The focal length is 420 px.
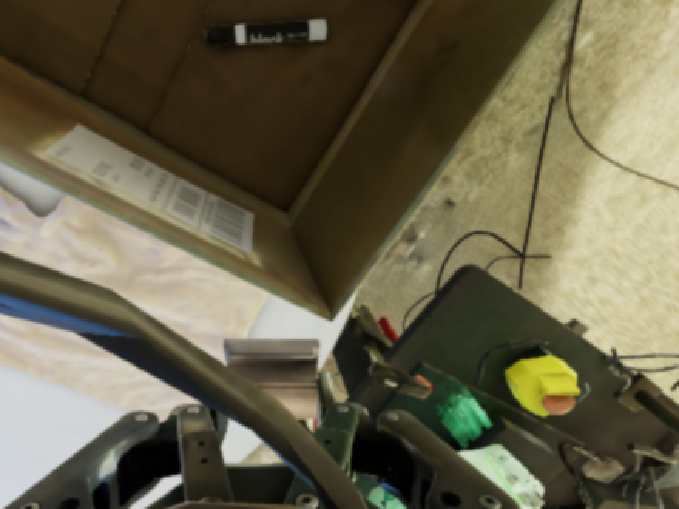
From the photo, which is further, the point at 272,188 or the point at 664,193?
the point at 664,193

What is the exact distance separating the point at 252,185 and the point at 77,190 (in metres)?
0.274

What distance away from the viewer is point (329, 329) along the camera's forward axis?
61.2 centimetres

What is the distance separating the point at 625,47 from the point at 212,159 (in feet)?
4.425

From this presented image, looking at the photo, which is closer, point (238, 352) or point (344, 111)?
point (238, 352)

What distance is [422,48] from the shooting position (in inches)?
14.12

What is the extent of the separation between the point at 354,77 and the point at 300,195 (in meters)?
0.138

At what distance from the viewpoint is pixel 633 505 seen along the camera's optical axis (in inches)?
31.87

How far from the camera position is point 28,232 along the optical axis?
17.64 inches

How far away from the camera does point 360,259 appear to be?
29.1 cm

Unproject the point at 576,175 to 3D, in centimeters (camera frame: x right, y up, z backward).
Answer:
(72.9, 24.6, -145.4)

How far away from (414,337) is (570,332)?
244mm

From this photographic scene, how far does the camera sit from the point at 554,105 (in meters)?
1.346

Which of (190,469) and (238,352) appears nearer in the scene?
(190,469)

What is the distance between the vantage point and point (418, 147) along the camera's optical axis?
0.294 meters

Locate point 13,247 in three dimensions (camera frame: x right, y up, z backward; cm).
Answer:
(-38.6, 0.9, -45.6)

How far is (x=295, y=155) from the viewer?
1.605 feet

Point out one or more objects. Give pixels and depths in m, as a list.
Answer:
- stop button [545,372]: 0.624 m
